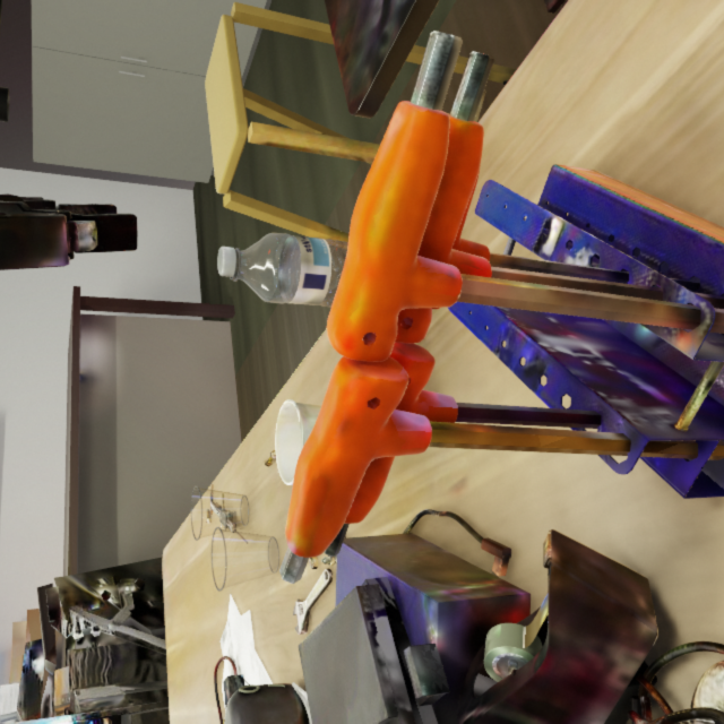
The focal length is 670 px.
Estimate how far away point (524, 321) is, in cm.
41.2
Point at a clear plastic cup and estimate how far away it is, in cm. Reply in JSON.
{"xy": [208, 515], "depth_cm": 116.1}
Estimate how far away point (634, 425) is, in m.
0.321
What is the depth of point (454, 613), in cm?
48.0
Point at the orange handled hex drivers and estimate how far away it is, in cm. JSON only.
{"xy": [404, 148], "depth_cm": 21.6}
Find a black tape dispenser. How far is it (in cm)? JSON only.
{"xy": [593, 631], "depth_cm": 38.2}
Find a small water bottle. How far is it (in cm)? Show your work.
Location: (290, 265)
Endpoints: (283, 303), (292, 235)
Span in the image = √((292 - 283)² + (303 - 235)²) = 69 px
True span ≈ 6.1 cm
Depth = focal length × true span / span in the image = 670 × 6.1 / 69 = 59.2 cm
